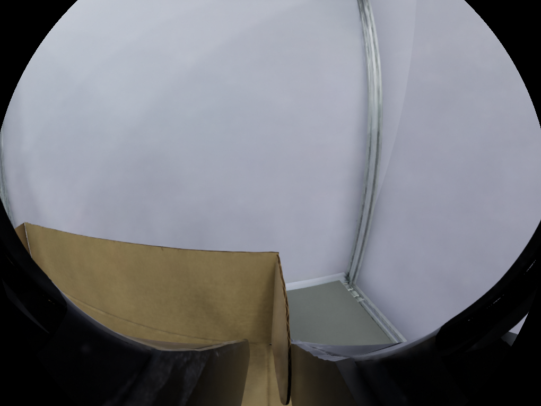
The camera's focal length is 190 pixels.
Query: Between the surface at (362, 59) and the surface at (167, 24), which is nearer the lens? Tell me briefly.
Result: The surface at (167, 24) is nearer.
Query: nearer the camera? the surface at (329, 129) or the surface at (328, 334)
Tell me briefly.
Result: The surface at (328, 334) is the nearer one.
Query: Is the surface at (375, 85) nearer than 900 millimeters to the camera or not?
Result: Yes.
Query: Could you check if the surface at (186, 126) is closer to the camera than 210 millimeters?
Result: No.
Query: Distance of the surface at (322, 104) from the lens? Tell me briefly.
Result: Maybe 387 millimeters.
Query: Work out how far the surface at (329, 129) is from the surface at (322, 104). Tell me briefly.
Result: Best guess: 62 millimeters.
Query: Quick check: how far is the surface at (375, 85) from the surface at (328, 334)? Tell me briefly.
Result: Around 579 millimeters, point to point.
